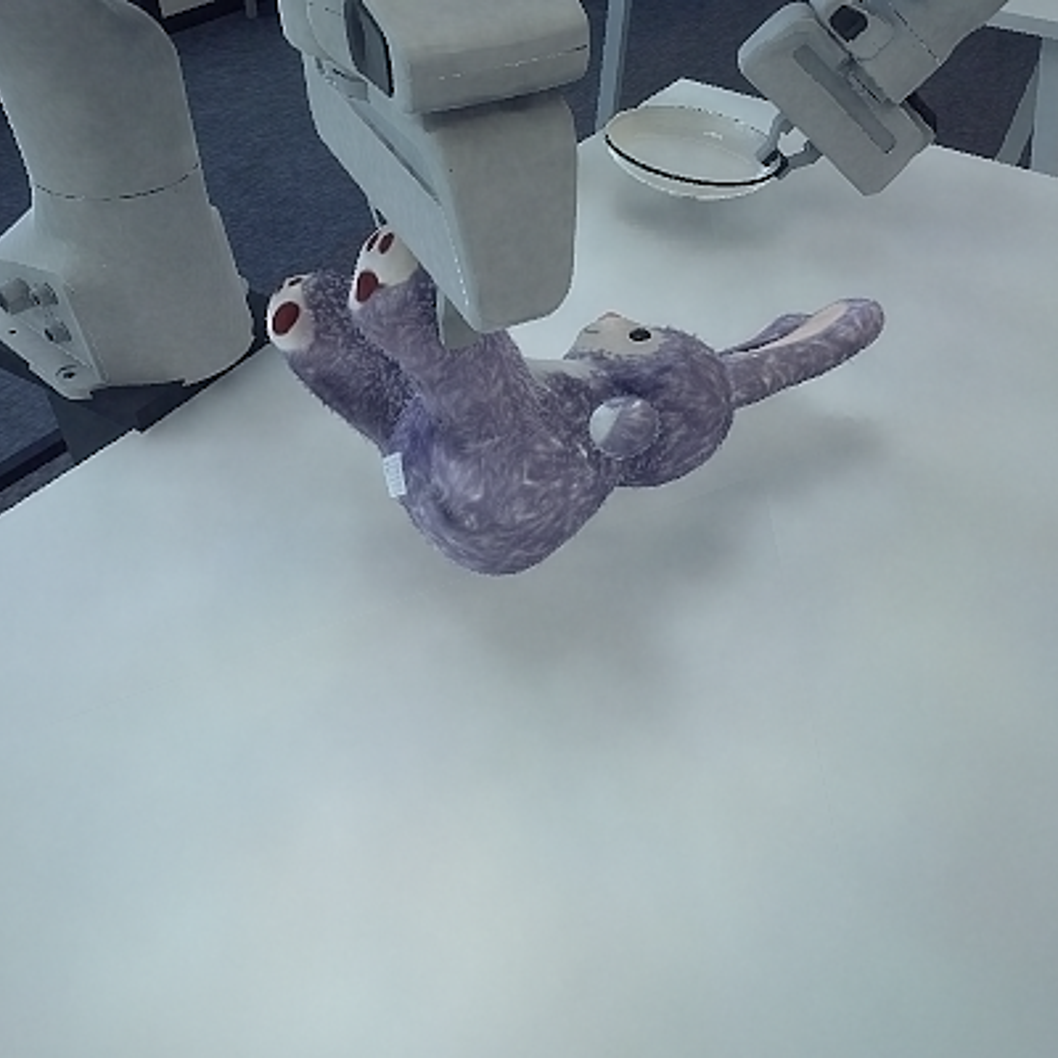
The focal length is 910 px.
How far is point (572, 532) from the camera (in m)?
0.50
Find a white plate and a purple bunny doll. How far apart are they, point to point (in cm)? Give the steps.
White plate: at (718, 160), depth ≈ 93.9 cm
Purple bunny doll: at (636, 406), depth ≈ 42.8 cm
Gap in the image plane ≈ 35.7 cm
Depth gap = 93.9 - 42.8 = 51.1 cm
Distance = √(gap in the image plane² + depth gap²) = √(35.7² + 51.1²) = 62.3 cm
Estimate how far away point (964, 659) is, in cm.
55.0
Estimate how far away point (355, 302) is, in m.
0.40
